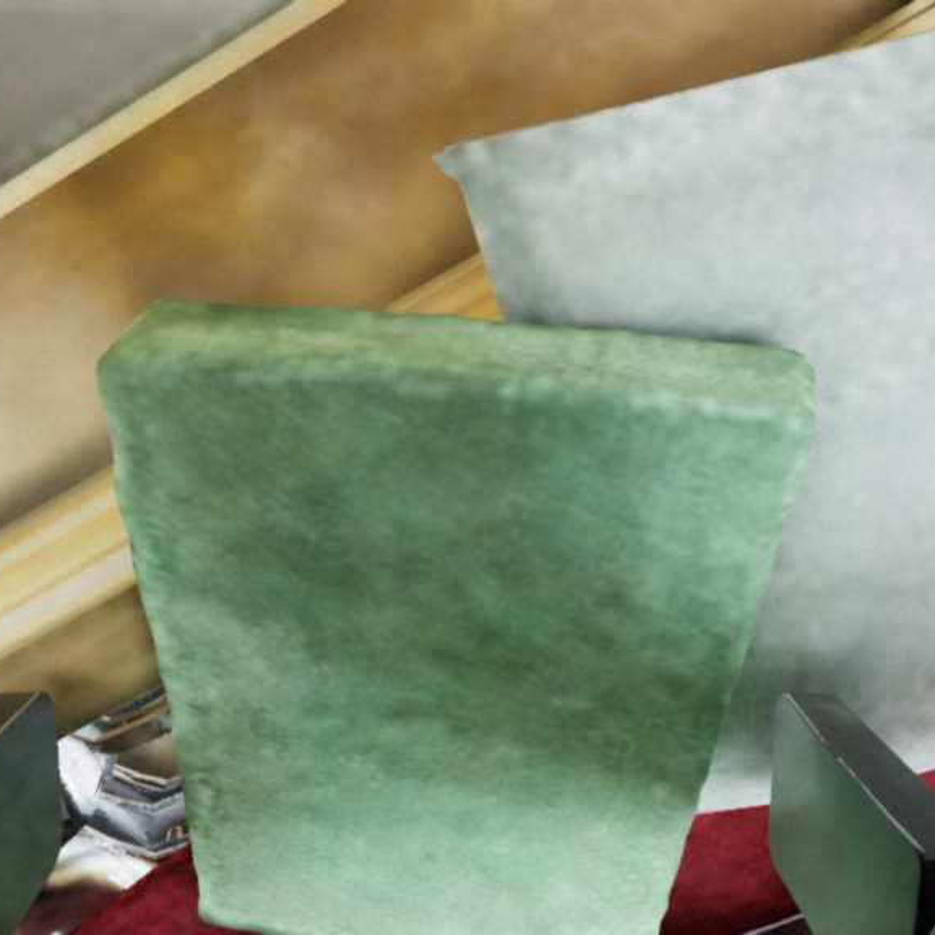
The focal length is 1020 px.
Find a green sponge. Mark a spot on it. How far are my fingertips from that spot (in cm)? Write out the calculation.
Where the fingertips would meet: pixel (417, 719), depth: about 13.5 cm
Green sponge: pixel (445, 716), depth: about 12.0 cm
Ahead = object depth - fingertip depth = 12.0 - 13.5 = -1.5 cm
Right of the fingertips: about 0.4 cm
Down from the fingertips: about -0.4 cm
Straight-line distance = sqrt(ahead^2 + right^2 + down^2) = sqrt((-1.5)^2 + 0.4^2 + (-0.4)^2) = 1.6 cm
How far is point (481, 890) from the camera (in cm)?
14.2
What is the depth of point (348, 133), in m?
0.171
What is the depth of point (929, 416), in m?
0.106
